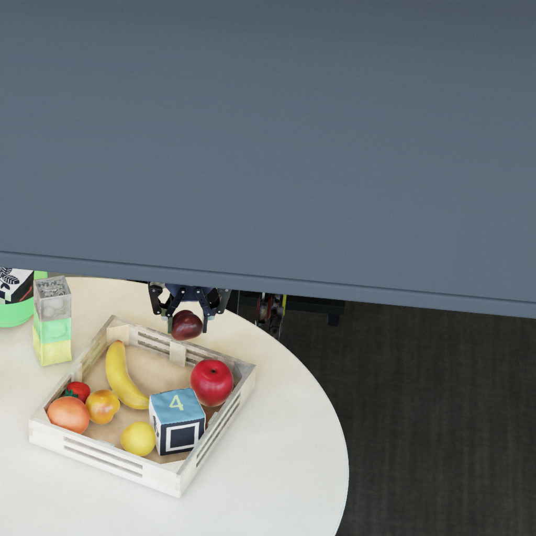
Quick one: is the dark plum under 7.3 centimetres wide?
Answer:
Yes.
